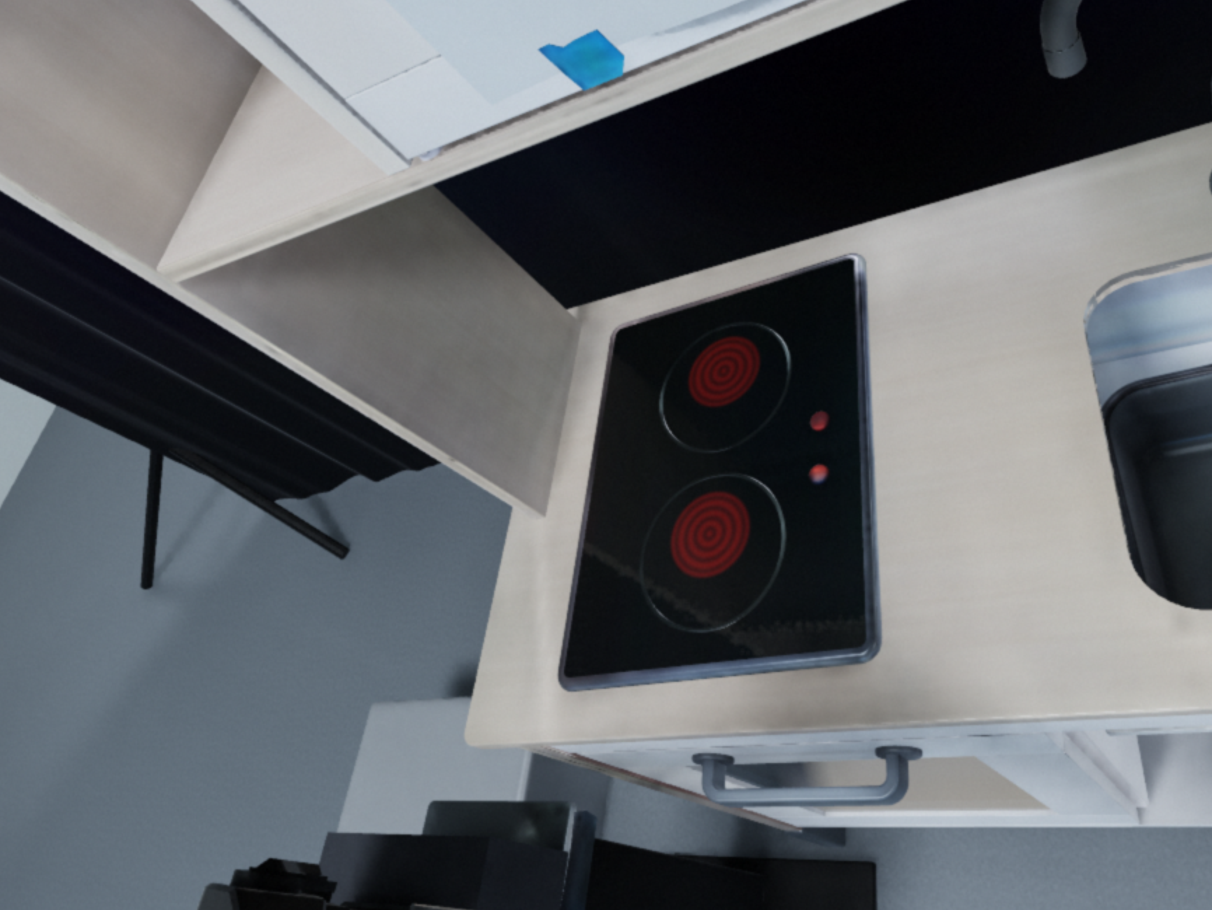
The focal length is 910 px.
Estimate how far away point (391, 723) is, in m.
1.15
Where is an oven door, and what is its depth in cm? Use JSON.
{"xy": [804, 790], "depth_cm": 55.5}
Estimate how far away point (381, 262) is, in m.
0.57
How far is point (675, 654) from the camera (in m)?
0.54
